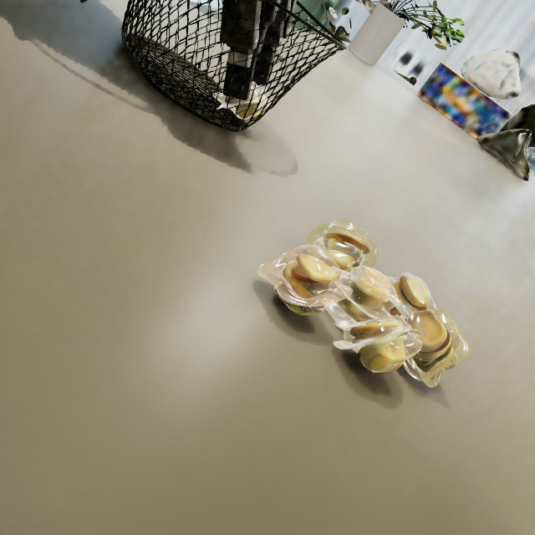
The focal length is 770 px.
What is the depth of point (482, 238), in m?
0.932
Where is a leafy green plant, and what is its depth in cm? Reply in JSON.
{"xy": [448, 35], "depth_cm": 183.5}
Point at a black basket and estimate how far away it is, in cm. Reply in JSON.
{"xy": [130, 47], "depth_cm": 65.2}
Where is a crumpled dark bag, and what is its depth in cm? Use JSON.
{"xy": [516, 145], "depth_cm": 181.9}
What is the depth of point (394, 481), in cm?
34.0
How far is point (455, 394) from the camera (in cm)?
46.6
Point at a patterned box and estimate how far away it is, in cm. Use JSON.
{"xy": [466, 99], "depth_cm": 196.5}
